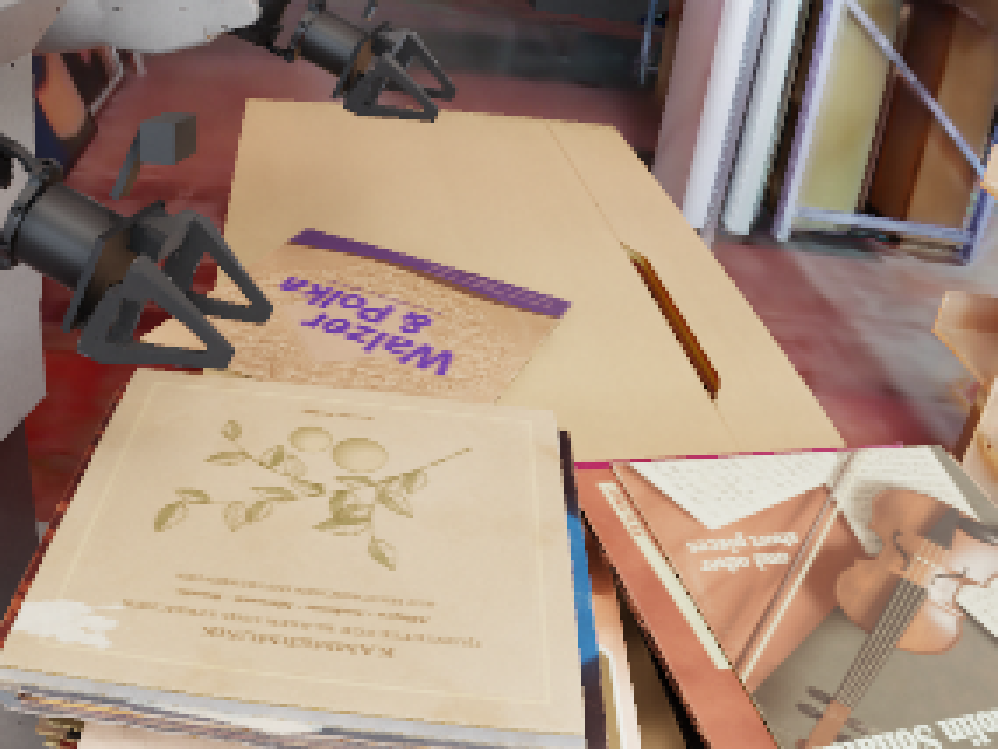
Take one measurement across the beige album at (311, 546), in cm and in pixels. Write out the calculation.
Real size ≈ 31.2 cm
Endpoints: (63, 519), (570, 575)
Size in the image = √((570 - 63)² + (575 - 519)²) = 510 px
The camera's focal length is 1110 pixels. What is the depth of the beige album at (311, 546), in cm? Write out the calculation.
Distance = focal length × real size / size in the image = 1110 × 31.2 / 510 = 67.9 cm
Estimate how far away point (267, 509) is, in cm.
69.0
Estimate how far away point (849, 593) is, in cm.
67.1
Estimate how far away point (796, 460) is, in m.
0.80
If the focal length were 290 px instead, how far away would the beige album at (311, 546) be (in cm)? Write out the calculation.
Distance = focal length × real size / size in the image = 290 × 31.2 / 510 = 17.7 cm
